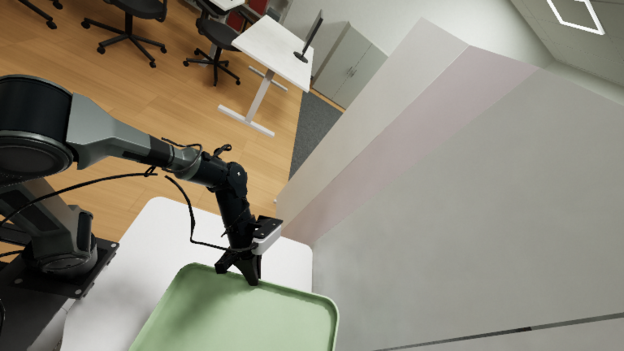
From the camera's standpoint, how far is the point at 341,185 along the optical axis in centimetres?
105.0

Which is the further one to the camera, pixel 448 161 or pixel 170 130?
pixel 170 130

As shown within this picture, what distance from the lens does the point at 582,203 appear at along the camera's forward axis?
31.5 centimetres

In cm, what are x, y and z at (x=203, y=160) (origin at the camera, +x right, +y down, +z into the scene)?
(-18.2, -2.5, 36.2)

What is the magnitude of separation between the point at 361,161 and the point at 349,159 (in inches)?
5.60

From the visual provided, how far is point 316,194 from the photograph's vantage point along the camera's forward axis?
1338mm

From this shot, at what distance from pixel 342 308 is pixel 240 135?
77.71 inches

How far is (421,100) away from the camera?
0.83 m

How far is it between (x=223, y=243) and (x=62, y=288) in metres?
0.36

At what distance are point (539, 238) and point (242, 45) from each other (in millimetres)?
2163

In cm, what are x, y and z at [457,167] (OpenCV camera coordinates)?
(34.0, -1.8, 50.6)

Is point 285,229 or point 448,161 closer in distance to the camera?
point 448,161

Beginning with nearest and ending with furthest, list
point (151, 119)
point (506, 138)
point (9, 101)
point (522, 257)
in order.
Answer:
point (9, 101) < point (522, 257) < point (506, 138) < point (151, 119)

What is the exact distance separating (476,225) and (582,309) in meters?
0.17

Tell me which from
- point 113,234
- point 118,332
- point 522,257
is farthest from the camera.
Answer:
point 113,234

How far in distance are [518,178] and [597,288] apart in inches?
7.20

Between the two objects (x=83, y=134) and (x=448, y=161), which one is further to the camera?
(x=448, y=161)

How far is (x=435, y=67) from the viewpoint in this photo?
0.84m

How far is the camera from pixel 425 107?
2.510ft

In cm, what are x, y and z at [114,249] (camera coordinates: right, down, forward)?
(-47.5, 17.9, 52.0)

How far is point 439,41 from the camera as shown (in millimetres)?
868

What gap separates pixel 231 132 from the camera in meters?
2.18

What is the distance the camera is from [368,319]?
1.803 feet
